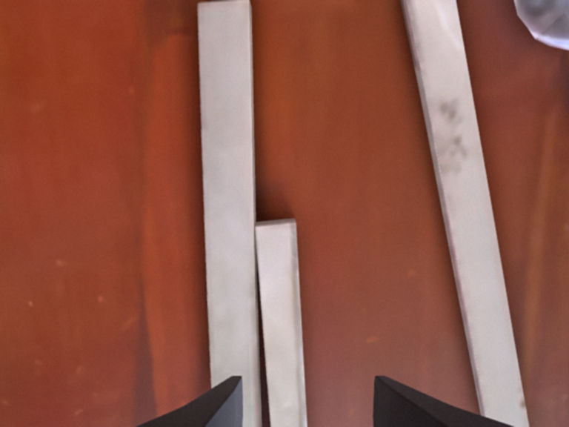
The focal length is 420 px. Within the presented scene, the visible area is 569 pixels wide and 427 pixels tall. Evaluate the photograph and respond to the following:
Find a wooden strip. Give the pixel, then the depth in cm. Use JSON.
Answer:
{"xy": [222, 144], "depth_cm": 13.4}

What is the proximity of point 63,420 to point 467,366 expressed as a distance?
156 millimetres

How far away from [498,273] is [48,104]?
163mm

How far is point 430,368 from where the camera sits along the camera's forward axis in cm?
15.9

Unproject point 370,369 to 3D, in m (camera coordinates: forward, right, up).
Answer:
(0.158, 0.033, -0.059)

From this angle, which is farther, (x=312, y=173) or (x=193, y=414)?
(x=312, y=173)

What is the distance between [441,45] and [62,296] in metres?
0.15

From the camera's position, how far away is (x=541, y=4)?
11.7cm

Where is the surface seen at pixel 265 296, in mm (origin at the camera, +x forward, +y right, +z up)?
(144, -7, -29)

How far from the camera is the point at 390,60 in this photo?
0.451ft

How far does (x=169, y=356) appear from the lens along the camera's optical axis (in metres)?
0.15

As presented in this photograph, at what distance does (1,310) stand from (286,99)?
0.13 metres

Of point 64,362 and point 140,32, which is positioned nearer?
point 140,32

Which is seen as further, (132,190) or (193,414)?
(132,190)

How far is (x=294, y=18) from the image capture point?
5.29 inches

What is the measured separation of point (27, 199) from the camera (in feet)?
0.47

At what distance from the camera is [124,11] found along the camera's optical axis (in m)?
0.13

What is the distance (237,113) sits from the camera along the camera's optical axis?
5.21 inches
